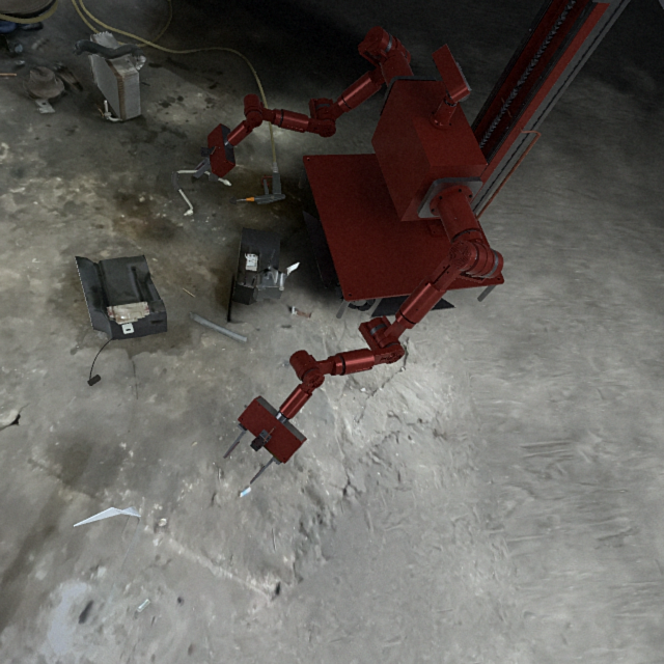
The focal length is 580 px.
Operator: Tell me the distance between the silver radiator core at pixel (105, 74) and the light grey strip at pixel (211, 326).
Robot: about 1.02 m
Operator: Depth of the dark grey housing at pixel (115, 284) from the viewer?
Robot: about 1.73 m
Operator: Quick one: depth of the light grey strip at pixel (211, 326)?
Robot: about 1.85 m
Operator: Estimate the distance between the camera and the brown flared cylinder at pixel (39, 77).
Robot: about 2.08 m
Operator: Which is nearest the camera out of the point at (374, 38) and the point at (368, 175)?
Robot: the point at (374, 38)
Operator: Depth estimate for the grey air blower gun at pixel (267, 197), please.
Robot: about 2.14 m
